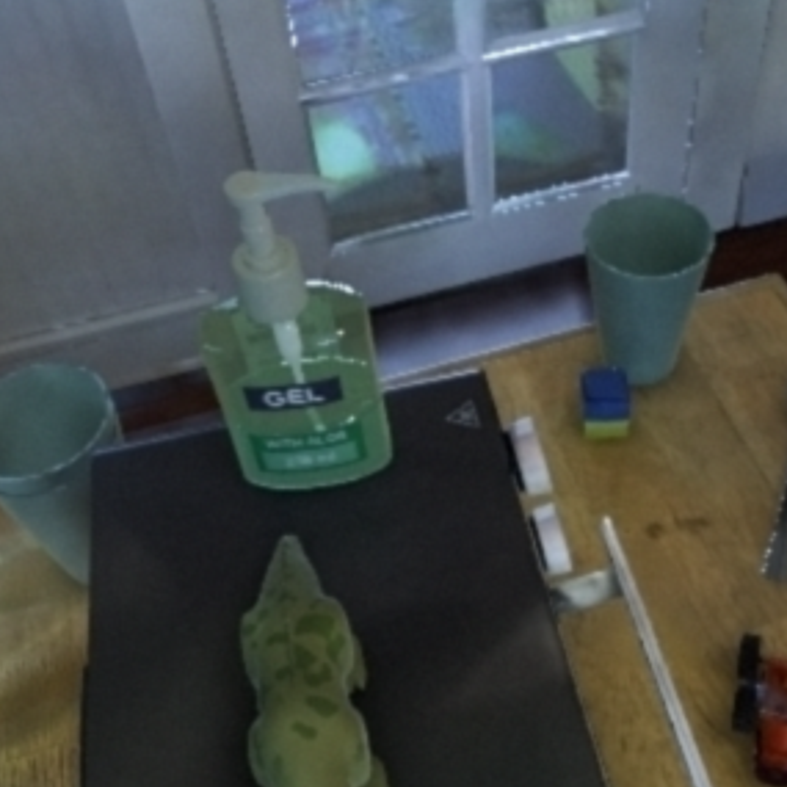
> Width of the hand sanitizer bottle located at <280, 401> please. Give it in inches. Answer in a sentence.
The hand sanitizer bottle located at <280, 401> is approximately 2.7 in in width.
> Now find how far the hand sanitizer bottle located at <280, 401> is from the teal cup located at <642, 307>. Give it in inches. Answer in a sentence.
Measured in 3D, the distance from the teal cup located at <642, 307> to the hand sanitizer bottle located at <280, 401> is 13.6 in.
